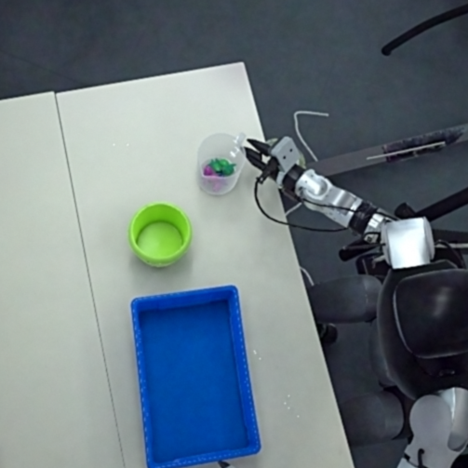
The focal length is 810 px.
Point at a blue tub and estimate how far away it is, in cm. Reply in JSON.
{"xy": [204, 424], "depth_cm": 147.4}
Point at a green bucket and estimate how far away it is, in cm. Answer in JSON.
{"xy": [159, 224], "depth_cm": 160.1}
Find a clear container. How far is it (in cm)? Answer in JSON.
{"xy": [230, 143], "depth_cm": 160.3}
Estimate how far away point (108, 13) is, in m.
2.609
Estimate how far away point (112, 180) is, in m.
1.621
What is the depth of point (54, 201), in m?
1.588
